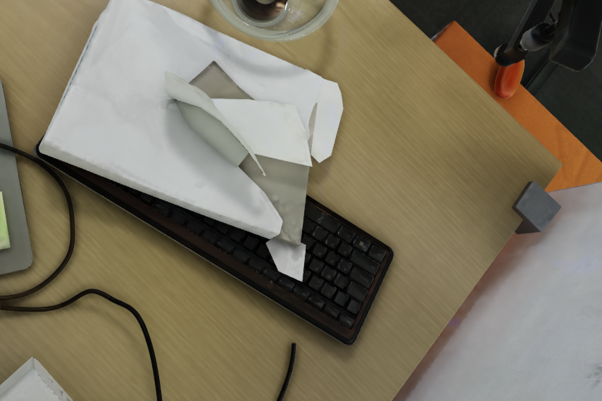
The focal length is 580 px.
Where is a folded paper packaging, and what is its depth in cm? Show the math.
Location: (199, 100)
Endpoints: (73, 71), (308, 177)
Apparent size = √((308 - 73)² + (177 - 71)²) = 258 px
Actual size ≈ 30.6 cm
Distance from the camera = focal length · actual size / apparent size = 580 · 30.6 / 258 = 68.8 cm
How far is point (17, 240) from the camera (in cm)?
66.8
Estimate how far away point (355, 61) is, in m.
0.798
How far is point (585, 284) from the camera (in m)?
0.663
